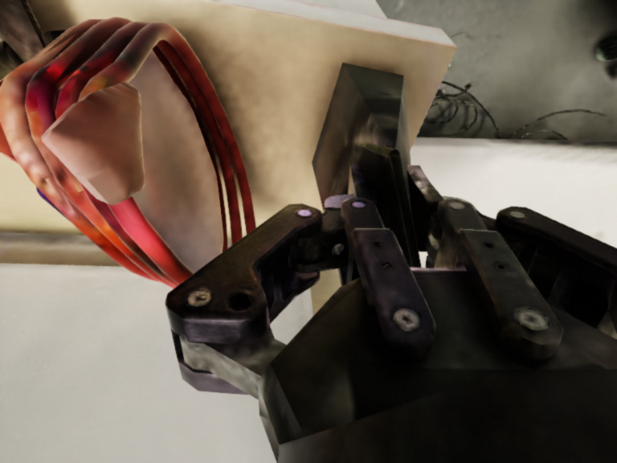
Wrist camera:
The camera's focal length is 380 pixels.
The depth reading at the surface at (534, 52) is 114.0 centimeters.
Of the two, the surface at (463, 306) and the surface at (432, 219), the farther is the surface at (432, 219).
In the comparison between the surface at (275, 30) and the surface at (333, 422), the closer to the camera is the surface at (333, 422).
